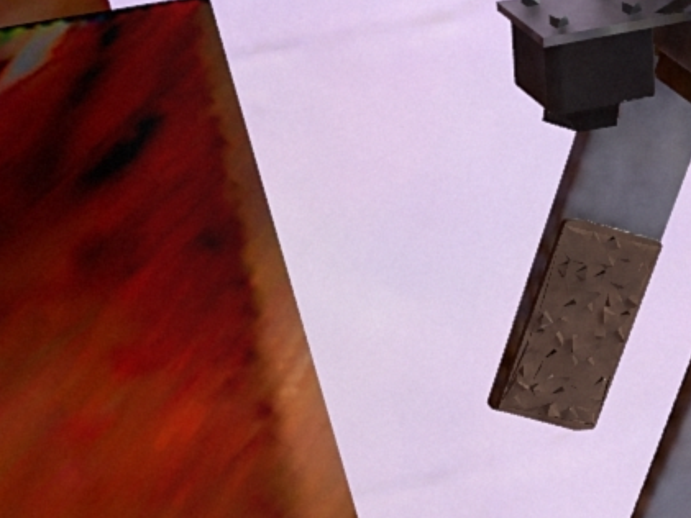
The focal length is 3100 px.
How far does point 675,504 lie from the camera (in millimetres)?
638

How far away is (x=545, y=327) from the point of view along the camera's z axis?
705mm

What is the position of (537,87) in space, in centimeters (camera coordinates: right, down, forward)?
(4.0, -3.5, 63.8)

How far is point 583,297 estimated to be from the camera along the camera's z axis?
706 mm

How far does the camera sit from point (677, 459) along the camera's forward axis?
63.4cm

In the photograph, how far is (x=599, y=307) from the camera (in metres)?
0.71

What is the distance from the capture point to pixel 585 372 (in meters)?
0.71

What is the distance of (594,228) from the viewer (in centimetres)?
70.1

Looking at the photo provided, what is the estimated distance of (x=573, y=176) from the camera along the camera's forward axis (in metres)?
0.70

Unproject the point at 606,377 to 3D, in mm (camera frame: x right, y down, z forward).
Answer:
(60, 27, 715)

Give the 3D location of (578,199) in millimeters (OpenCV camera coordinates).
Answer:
(53, -14, 699)

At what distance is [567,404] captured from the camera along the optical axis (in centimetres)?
71.4
